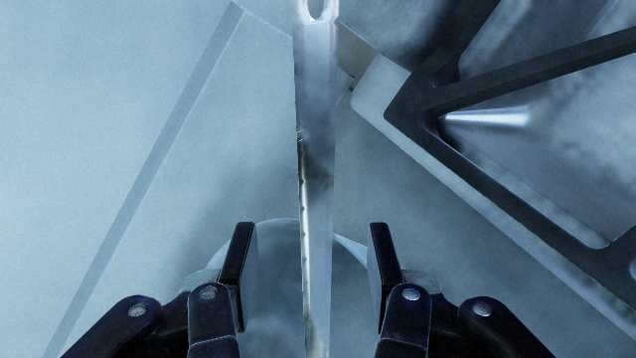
Query: Can you measure pixel (309, 169) to pixel (116, 342)? In centimeters, please.
Result: 10.1
Query: Camera-to-pixel (553, 34) range? In centimeters, please.
Result: 22.6
Query: Using depth, how far is pixel (466, 189) from pixel (553, 34)? In centimeters, please.
Result: 9.8
Query: Roughly how much farther back than pixel (309, 169) is pixel (466, 189)? In centimeters, please.
Result: 3.3
Query: For this image, determine the depth of pixel (116, 342). In centimeters, please.
Result: 10.6
Query: If I'm looking through this camera, how far away is pixel (518, 71)? In centimeters, please.
Result: 17.8
Query: does pixel (374, 332) exceed 12 cm in distance from the camera
True or false?
Result: true
